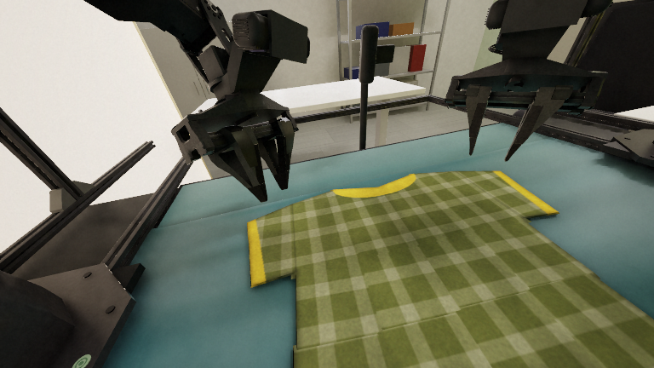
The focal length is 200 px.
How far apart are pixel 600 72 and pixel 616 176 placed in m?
0.240

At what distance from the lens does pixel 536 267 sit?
0.217 meters

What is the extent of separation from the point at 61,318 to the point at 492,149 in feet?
2.252

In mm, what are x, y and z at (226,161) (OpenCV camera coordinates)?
(-118, -27, 237)

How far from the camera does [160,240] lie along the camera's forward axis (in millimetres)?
301

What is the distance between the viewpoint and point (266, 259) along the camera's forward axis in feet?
0.830

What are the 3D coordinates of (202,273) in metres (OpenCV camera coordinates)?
(-0.156, 0.111, 0.251)

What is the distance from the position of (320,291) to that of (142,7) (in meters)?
0.333

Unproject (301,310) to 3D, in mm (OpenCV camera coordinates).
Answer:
(-25, 127, 201)

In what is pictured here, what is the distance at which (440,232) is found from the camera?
10.38 inches

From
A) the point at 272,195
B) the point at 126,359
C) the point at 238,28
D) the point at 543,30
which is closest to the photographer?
the point at 238,28

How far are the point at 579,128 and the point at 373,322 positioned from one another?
722 mm

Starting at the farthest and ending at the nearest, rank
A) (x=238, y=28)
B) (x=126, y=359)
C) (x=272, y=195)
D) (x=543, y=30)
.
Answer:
(x=272, y=195) → (x=543, y=30) → (x=126, y=359) → (x=238, y=28)

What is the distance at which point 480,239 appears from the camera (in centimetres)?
25.0

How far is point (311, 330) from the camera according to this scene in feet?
0.610

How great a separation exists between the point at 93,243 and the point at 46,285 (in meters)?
0.108

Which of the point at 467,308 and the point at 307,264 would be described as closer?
the point at 467,308

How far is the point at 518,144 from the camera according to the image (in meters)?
0.269

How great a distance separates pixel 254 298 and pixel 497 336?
231 mm

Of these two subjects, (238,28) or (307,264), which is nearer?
(238,28)

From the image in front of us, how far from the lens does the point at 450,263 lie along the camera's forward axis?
228 mm

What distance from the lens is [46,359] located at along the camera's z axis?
165mm
